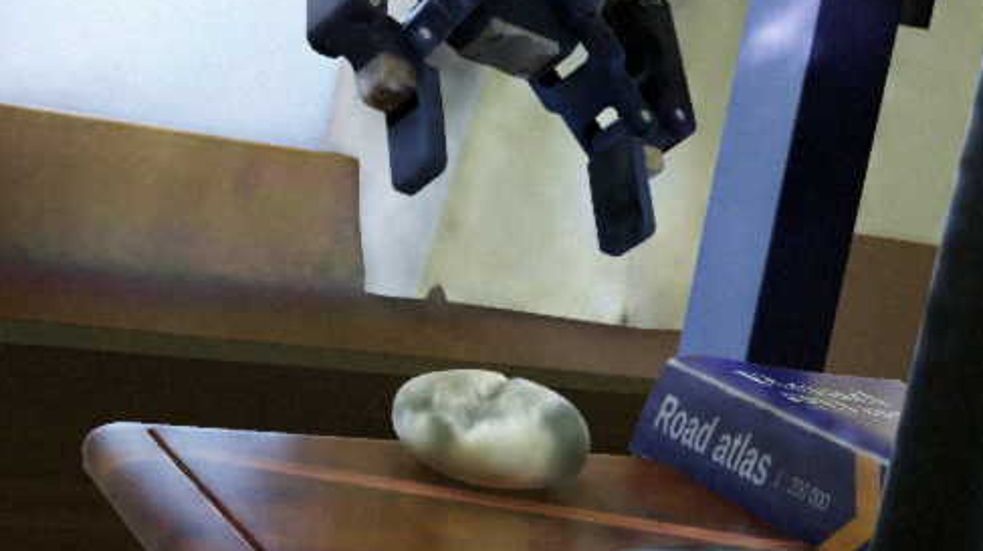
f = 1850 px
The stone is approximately 6.0cm in width.
